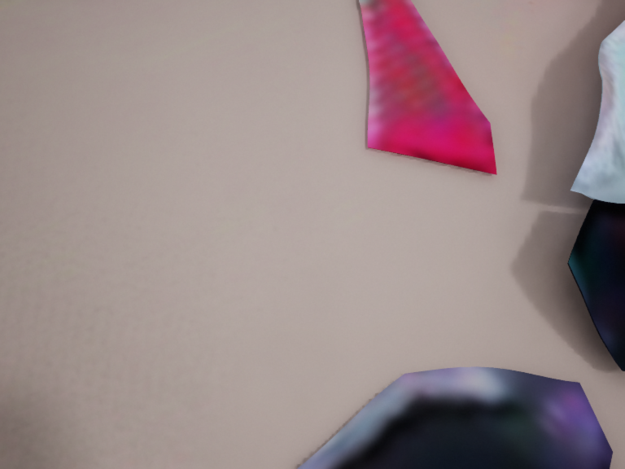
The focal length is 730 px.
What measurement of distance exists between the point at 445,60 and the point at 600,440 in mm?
155

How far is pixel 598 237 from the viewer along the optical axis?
0.244 metres

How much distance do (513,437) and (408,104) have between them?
13.1cm

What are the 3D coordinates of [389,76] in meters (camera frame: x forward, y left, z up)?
(0.293, -0.031, 0.063)

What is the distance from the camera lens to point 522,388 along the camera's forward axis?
23.7cm

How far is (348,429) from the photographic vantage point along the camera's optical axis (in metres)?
0.230

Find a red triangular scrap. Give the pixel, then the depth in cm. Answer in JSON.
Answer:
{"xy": [426, 127], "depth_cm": 28.2}

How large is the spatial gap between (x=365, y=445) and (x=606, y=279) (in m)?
0.095

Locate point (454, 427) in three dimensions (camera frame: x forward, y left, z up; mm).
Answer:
(231, -45, -61)

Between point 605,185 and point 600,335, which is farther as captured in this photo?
point 605,185

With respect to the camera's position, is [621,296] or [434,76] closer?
[621,296]

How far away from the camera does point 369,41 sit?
30.1 centimetres

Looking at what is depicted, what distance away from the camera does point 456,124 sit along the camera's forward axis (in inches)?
11.14

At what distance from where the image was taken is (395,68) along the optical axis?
29.5 centimetres

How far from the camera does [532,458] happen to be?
0.227m

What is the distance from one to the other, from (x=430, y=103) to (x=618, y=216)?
0.083 m

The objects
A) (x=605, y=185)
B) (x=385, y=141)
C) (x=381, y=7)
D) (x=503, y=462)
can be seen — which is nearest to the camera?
(x=503, y=462)

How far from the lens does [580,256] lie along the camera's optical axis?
0.783ft
